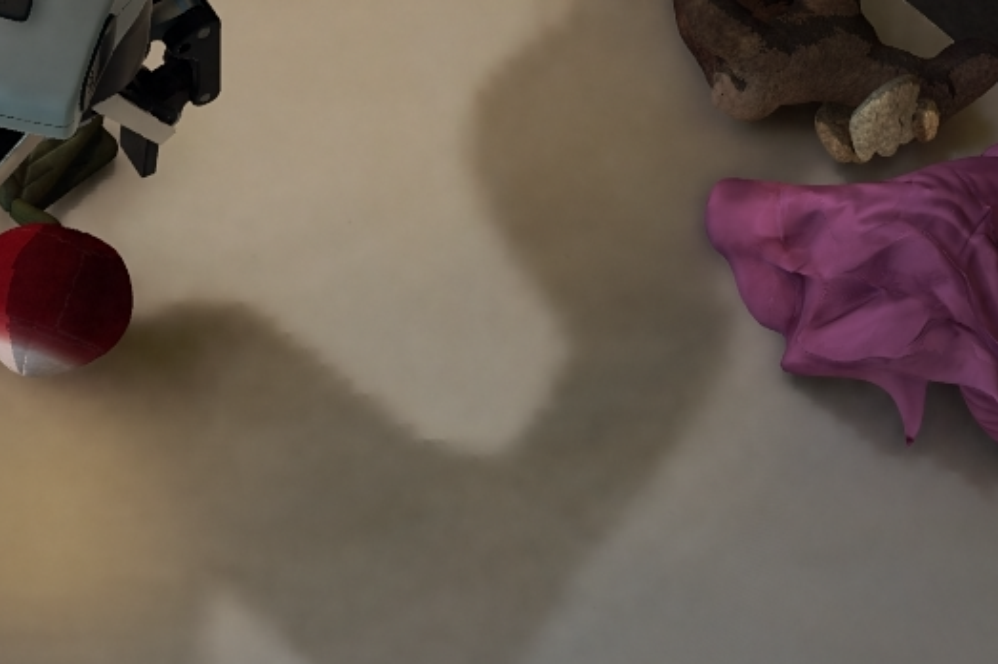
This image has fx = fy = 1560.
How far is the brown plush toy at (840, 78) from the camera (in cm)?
93.8
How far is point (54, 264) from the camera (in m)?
0.727
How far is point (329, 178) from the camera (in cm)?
86.7
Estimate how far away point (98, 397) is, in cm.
78.4
